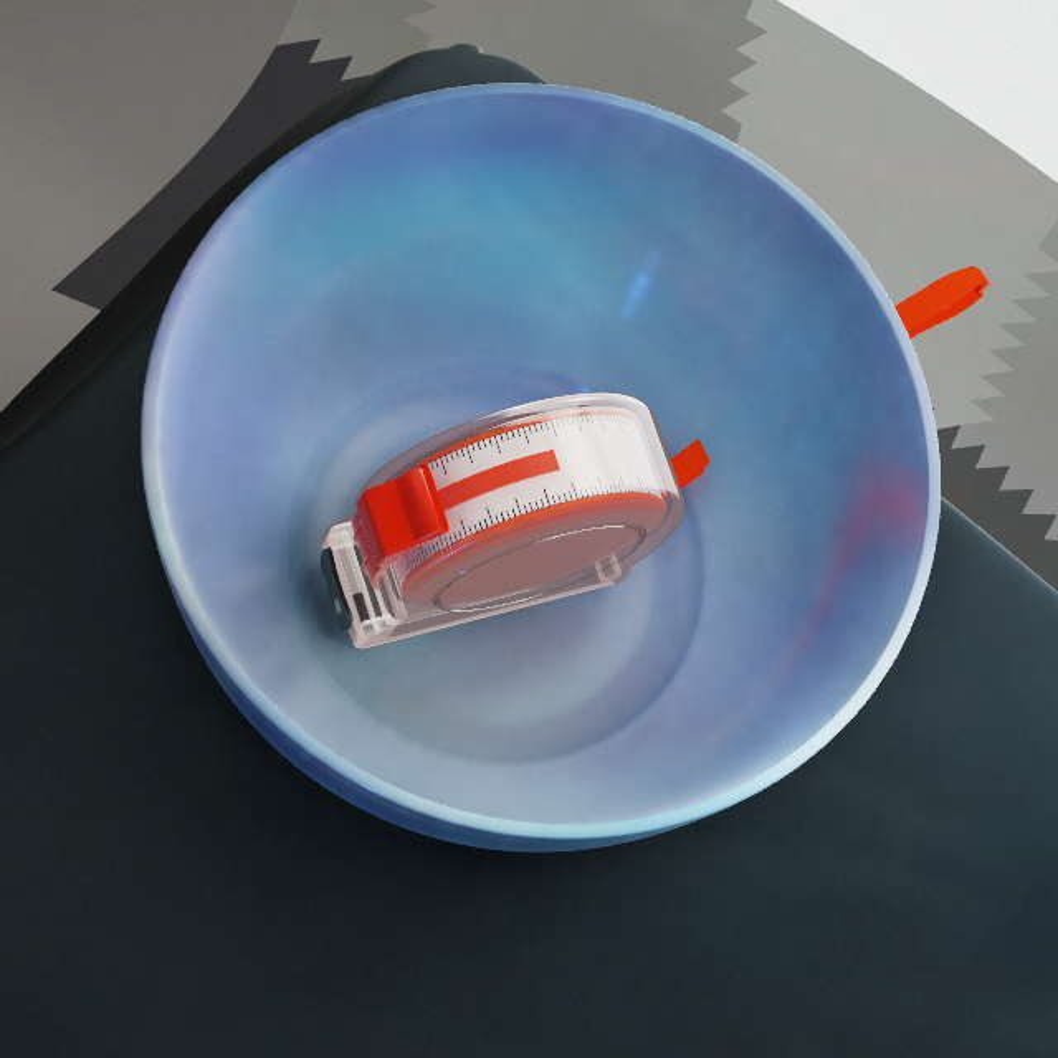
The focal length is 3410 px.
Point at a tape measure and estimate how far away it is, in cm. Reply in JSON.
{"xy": [528, 506], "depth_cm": 62.3}
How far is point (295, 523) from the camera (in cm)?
68.0
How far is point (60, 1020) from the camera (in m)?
0.647
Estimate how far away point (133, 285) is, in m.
0.754
